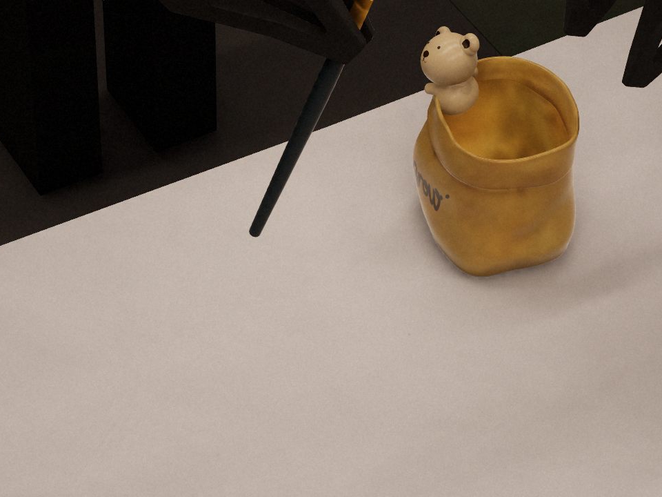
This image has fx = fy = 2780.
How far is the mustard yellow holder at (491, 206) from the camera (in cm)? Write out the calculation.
True size ≈ 10.5 cm
Edges: (490, 276), (499, 56)
Apparent size = √((499 − 490)² + (276 − 56)²) = 220 px
Distance = focal length × true size ÷ apparent size = 2780 × 10.5 ÷ 220 = 132.7 cm
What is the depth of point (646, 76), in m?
1.25
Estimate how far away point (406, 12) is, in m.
2.14
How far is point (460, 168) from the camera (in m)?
1.28
